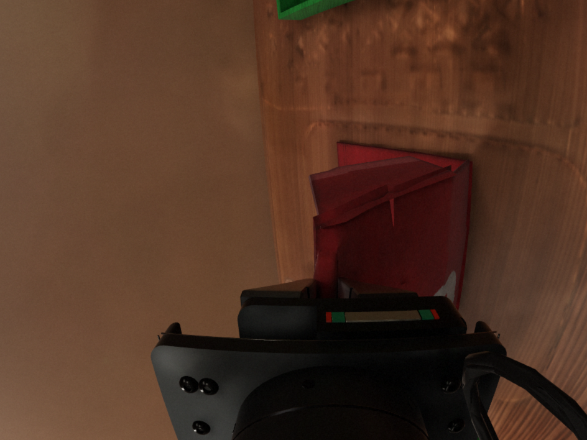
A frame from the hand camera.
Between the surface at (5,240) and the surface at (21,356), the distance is 22.4 cm.
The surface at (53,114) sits 43.4 cm from the camera.
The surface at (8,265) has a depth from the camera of 44.6 cm.
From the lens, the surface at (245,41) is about 57.4 cm away.
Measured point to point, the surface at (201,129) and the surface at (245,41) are 17.7 cm apart.
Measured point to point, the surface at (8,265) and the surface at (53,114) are 25.2 cm apart.
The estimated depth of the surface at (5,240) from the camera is 43.5 cm.
